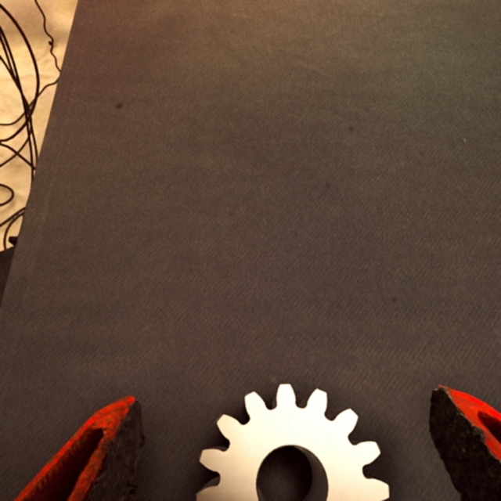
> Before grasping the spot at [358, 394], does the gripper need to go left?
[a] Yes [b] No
b
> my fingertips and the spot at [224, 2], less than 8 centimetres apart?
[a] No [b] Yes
a
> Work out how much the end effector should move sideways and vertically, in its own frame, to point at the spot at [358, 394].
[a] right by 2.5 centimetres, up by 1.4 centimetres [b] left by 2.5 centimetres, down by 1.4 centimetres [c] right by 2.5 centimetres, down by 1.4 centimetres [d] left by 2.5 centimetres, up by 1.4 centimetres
c
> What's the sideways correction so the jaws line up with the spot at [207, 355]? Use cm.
Left by 2.0 centimetres
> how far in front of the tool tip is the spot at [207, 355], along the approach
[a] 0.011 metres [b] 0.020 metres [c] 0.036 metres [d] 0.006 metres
c
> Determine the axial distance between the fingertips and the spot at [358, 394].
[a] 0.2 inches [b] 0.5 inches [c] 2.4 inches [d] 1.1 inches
d
